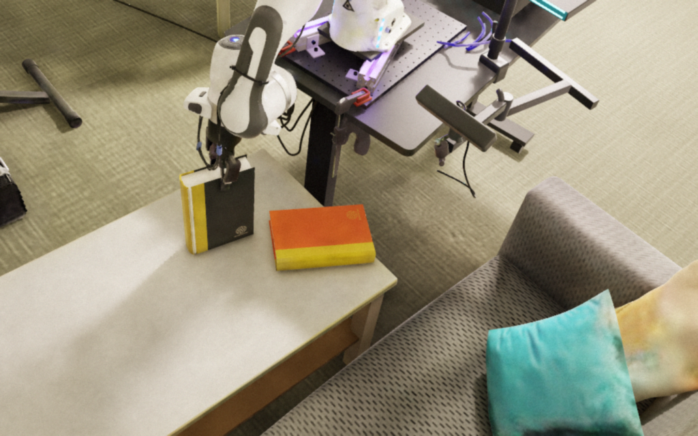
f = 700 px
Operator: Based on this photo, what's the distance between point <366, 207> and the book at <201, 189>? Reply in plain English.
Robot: About 1.00 m.
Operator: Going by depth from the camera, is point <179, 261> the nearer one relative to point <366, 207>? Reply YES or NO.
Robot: YES
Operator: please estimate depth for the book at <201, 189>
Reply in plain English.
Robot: Approximately 1.53 m.
